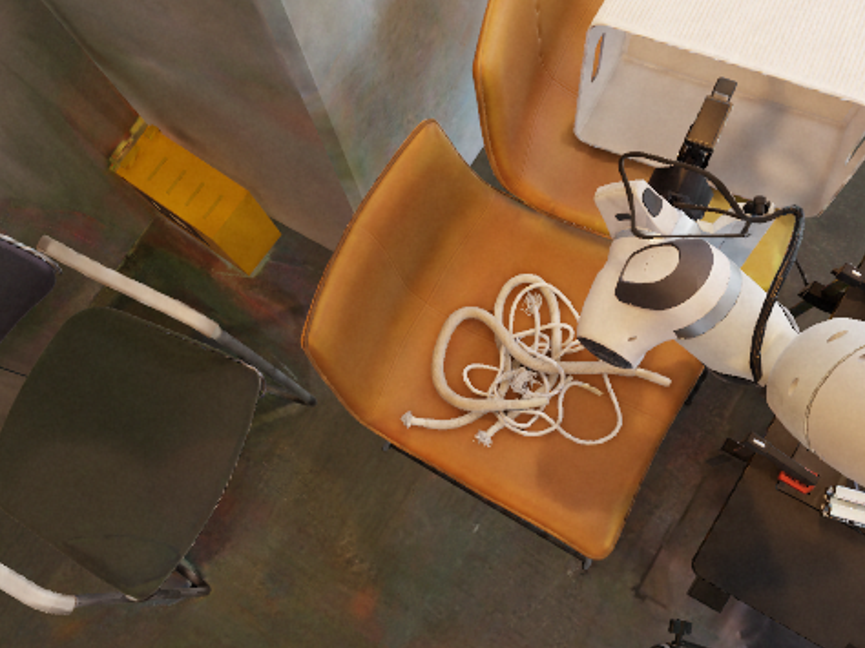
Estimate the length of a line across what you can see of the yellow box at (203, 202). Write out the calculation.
Actual size ≈ 40.2 cm
Edges: (129, 150), (269, 248)
Apparent size = √((269 - 129)² + (248 - 150)²) = 171 px
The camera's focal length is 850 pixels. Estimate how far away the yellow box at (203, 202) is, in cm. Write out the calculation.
Depth = focal length · actual size / apparent size = 850 · 40.2 / 171 = 199.8 cm
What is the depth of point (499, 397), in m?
1.288
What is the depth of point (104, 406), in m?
1.687
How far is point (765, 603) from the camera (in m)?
1.102
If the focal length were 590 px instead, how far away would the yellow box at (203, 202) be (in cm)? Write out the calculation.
Depth = focal length · actual size / apparent size = 590 · 40.2 / 171 = 138.7 cm
